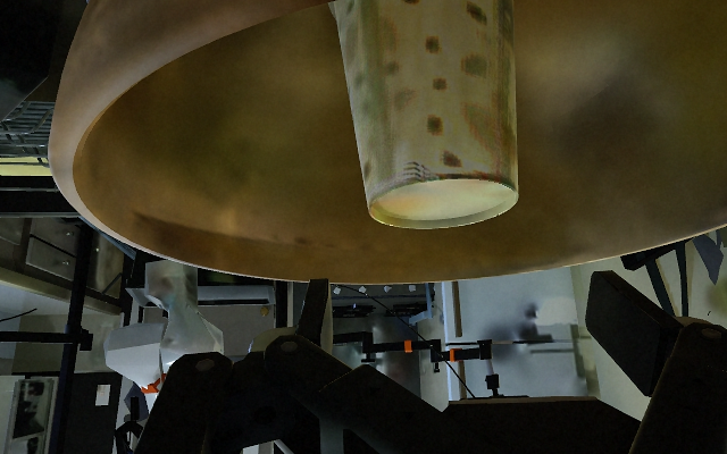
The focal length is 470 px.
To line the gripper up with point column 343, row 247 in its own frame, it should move 0.04 m to the left and 0.04 m down.
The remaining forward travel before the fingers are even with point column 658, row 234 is 0.08 m.
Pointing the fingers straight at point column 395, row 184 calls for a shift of 0.02 m to the left and 0.03 m up.
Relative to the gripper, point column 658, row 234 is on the right.
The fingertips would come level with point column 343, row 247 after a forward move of 0.14 m.
